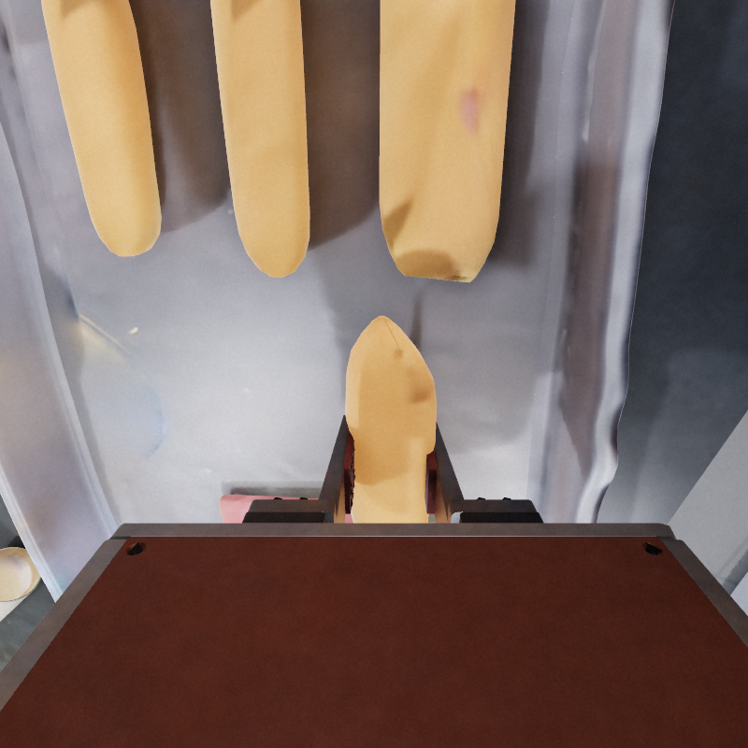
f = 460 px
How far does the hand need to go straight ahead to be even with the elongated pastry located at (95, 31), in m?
0.025m
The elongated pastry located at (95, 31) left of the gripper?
yep
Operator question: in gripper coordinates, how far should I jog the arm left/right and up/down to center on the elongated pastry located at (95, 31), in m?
left 0.114m, up 0.164m
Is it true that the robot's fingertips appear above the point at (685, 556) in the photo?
yep
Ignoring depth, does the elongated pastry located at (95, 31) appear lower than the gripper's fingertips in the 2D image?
nope
